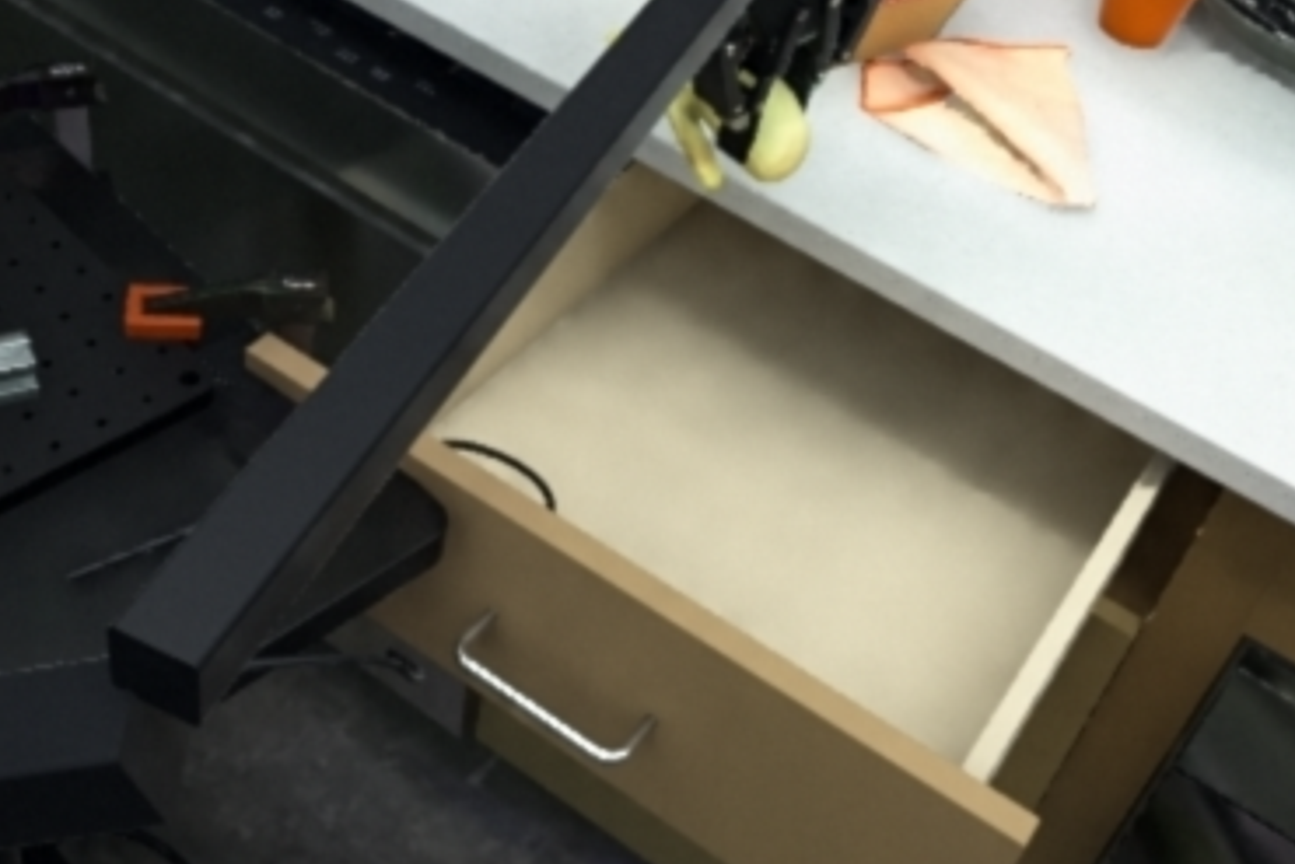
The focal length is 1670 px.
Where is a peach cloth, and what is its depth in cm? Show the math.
Position in the image: (995, 120)
Opposite edges: (861, 110), (1084, 128)
Apparent size = √((1084 - 861)² + (128 - 110)²) = 224 px
Real size ≈ 14.9 cm
Depth = focal length × real size / apparent size = 1670 × 14.9 / 224 = 111.1 cm
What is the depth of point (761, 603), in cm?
98.3
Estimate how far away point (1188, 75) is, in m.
1.206
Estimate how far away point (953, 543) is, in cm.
104.3
